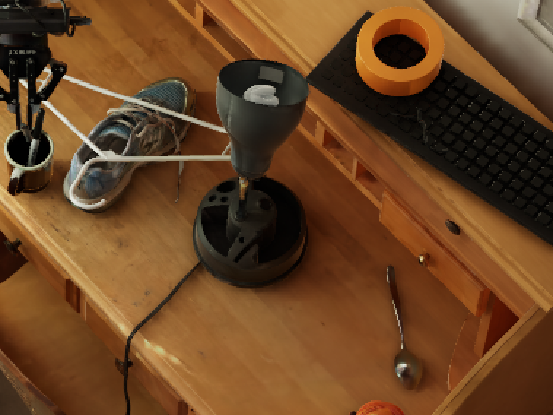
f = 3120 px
Quick check: the orange tape roll near (380, 75) wider than 0.047 meters? True or false?
True

What's the range from the camera to the desk lamp near (250, 250)?
4.57 meters

